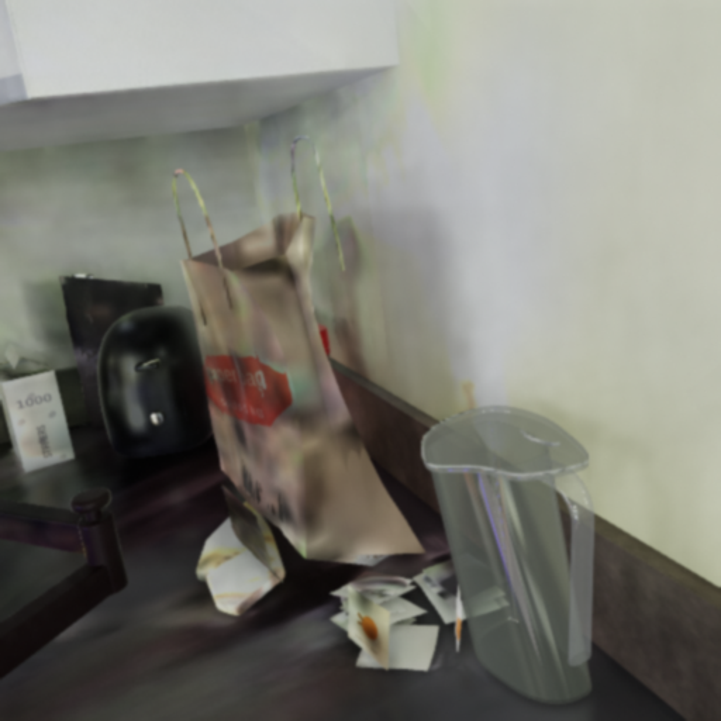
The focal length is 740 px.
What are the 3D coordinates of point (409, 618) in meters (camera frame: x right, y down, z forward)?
(0.041, 0.218, 0.624)

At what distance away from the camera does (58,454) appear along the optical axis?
1.101 metres

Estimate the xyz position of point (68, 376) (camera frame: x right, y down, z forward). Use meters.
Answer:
(-0.491, 0.027, 1.242)

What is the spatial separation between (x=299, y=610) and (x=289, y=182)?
0.666m

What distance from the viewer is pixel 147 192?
1250 mm

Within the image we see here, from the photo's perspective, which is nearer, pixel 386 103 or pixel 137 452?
pixel 386 103

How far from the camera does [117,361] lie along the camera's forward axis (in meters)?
1.047

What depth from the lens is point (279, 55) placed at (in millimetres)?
658

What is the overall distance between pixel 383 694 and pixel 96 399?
849 mm

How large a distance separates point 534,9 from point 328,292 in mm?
586

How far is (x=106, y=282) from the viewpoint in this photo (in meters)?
1.209

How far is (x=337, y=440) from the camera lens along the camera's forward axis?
0.641 metres

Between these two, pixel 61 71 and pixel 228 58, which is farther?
pixel 228 58

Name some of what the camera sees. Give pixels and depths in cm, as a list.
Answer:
- pitcher lid [493,434]: 52.3 cm
- brown paper bag [325,494]: 64.5 cm
- white cardboard box [42,440]: 108.6 cm
- wrapper [233,582]: 69.0 cm
- packet [368,623]: 57.8 cm
- clear pitcher [531,583]: 49.4 cm

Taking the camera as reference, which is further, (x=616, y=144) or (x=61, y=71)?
(x=61, y=71)

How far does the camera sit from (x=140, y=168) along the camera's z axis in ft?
4.062

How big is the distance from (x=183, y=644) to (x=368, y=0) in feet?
1.954

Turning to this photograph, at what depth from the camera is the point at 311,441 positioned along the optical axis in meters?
0.626
